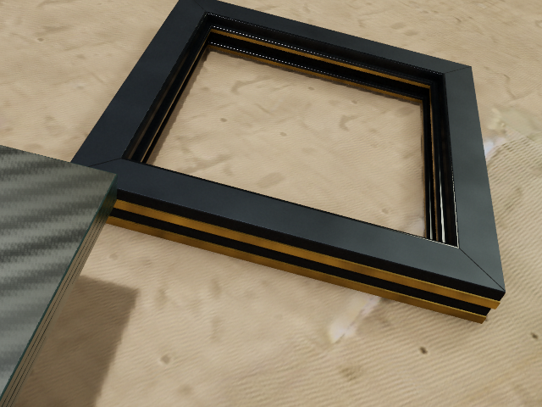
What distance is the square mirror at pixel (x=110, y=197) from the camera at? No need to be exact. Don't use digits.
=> eight inches
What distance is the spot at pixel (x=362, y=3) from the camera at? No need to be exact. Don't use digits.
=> twenty-one inches
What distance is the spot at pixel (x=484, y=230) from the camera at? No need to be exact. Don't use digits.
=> twelve inches
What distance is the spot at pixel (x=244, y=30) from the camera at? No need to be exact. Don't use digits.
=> seventeen inches
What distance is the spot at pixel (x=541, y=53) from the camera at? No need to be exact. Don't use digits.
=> twenty-one inches
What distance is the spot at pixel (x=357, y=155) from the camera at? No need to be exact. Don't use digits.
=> fifteen inches
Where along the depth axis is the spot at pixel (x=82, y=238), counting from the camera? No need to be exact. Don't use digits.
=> seven inches
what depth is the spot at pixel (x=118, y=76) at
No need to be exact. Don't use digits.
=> fifteen inches
